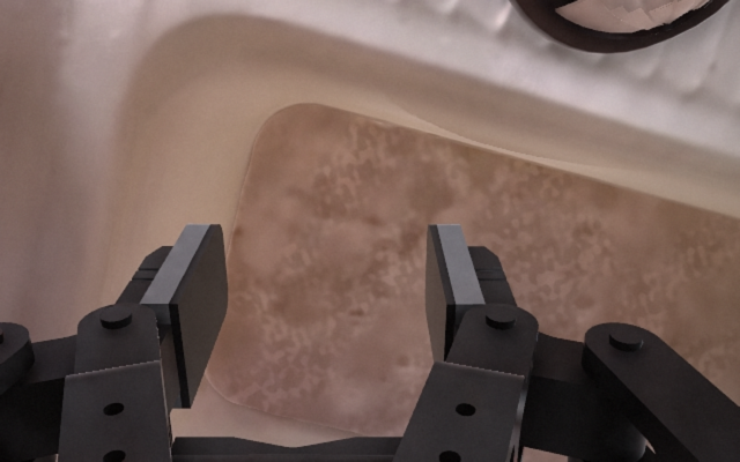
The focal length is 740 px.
(1) distance camera the surface at (x=724, y=411)
Solution: 3.8 inches
(2) Estimate how far from the lens the surface at (x=436, y=333) is.
Solution: 5.6 inches
(3) At what distance from the camera does the surface at (x=158, y=364) appear?
Solution: 3.9 inches
(4) Answer this for the image: the surface at (x=165, y=251) closer to the camera than the surface at (x=596, y=420)? (Y/N)
Solution: N
(5) how far between the surface at (x=724, y=411) and the surface at (x=158, y=364)
Solution: 3.0 inches
(6) How far from the camera would you say the surface at (x=434, y=431) is?
Solution: 3.4 inches
